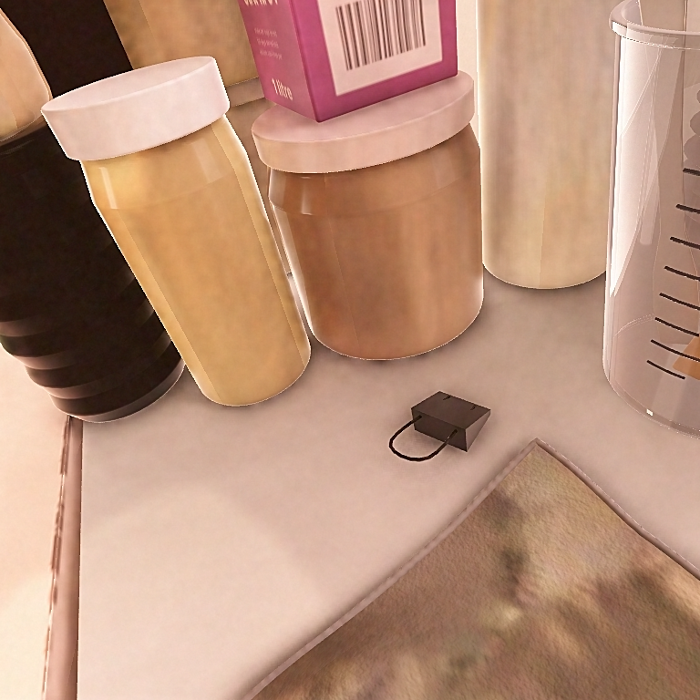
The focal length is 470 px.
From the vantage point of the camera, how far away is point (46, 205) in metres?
0.180

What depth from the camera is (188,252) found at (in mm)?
178

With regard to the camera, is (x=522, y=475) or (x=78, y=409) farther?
(x=78, y=409)

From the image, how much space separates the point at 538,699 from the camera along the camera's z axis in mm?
122

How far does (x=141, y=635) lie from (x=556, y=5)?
0.266 m

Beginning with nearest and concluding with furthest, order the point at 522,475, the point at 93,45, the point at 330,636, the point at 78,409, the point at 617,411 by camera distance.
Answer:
1. the point at 330,636
2. the point at 522,475
3. the point at 617,411
4. the point at 78,409
5. the point at 93,45

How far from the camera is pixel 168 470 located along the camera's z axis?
0.212 meters

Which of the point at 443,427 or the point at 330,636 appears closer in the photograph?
the point at 330,636

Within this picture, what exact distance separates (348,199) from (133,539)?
15.9cm

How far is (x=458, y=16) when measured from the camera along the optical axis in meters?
0.762

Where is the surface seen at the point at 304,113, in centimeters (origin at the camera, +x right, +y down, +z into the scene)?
(-1.9, -9.7, 19.5)

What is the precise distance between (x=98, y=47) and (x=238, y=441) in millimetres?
272

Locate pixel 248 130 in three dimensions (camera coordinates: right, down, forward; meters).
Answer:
(-0.056, -0.122, 0.263)

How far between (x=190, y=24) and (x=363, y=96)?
0.351 feet

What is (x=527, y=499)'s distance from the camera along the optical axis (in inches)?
6.38

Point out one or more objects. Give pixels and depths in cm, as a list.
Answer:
- yellow jar (245, 350): 21.1 cm
- black clip (448, 412): 19.1 cm

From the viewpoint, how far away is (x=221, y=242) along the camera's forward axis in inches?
7.12

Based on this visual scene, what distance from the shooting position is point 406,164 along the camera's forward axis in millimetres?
180
